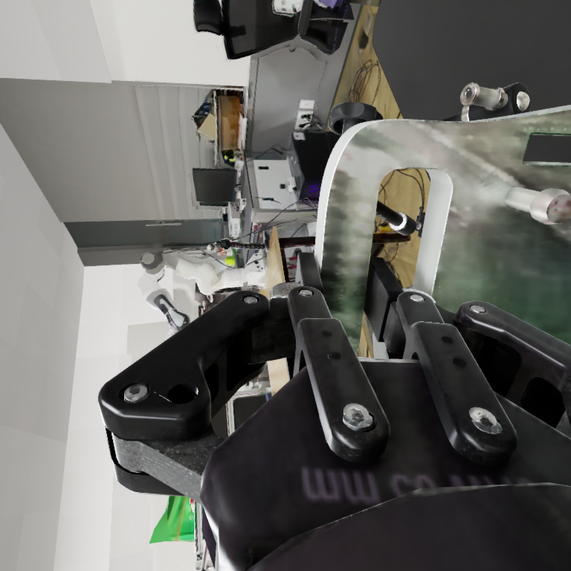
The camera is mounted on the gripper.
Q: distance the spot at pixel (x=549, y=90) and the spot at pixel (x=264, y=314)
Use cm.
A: 51.6 cm
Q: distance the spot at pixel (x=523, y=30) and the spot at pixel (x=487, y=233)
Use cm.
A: 49.4 cm
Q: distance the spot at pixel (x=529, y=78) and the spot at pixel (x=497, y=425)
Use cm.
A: 55.4 cm
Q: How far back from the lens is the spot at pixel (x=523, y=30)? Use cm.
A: 47.1 cm
